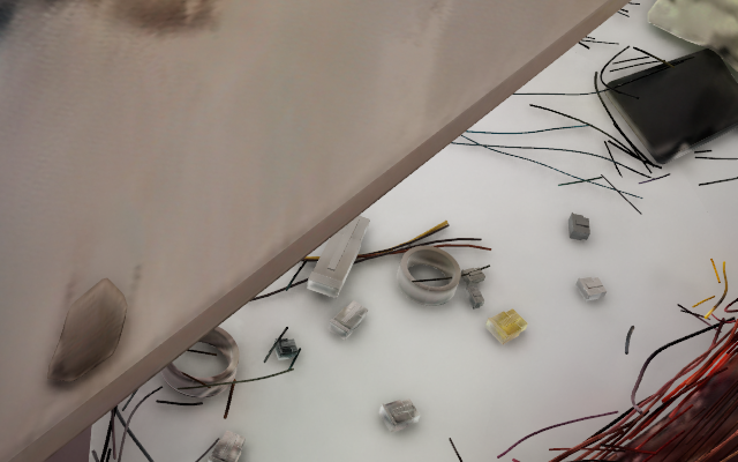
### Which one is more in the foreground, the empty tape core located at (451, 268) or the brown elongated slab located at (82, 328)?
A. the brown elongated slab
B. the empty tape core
A

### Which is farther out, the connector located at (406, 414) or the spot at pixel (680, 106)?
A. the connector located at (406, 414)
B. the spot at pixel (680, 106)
B

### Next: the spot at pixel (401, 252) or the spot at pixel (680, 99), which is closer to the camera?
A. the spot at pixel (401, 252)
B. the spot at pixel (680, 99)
A

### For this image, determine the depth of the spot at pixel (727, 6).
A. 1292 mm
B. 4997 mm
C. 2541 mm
A

